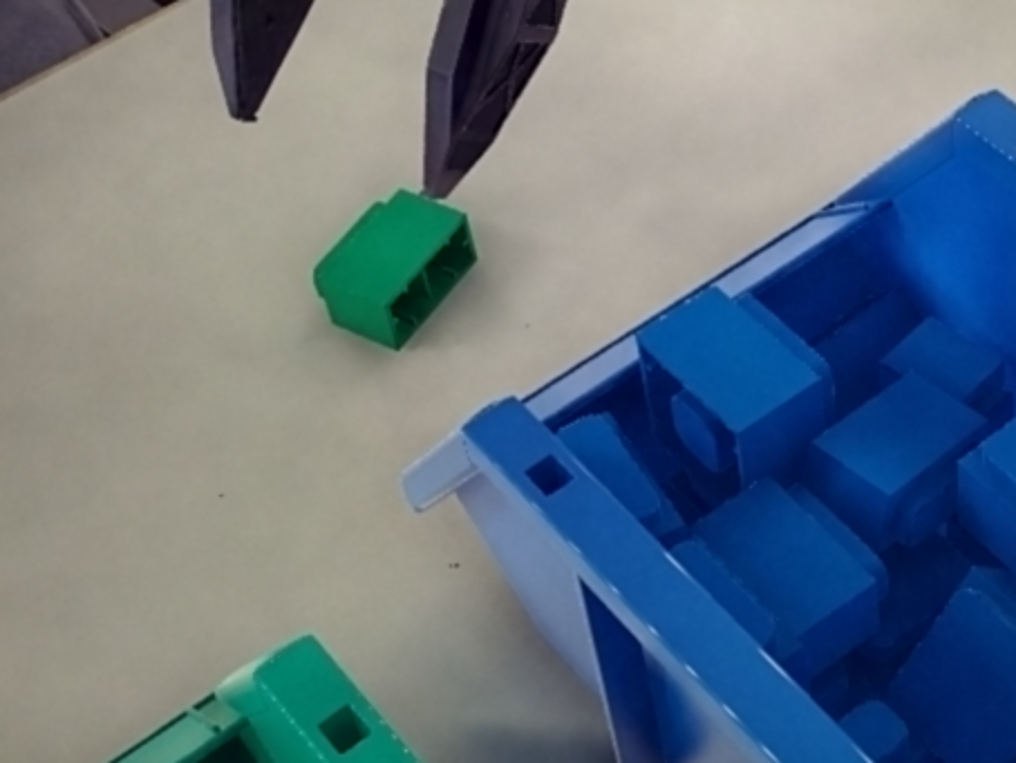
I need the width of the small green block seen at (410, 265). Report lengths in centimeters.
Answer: About 3.6 cm
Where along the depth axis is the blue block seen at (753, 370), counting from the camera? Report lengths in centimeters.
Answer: About 39.2 cm
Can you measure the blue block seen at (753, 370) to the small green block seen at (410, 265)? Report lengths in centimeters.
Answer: About 11.2 cm
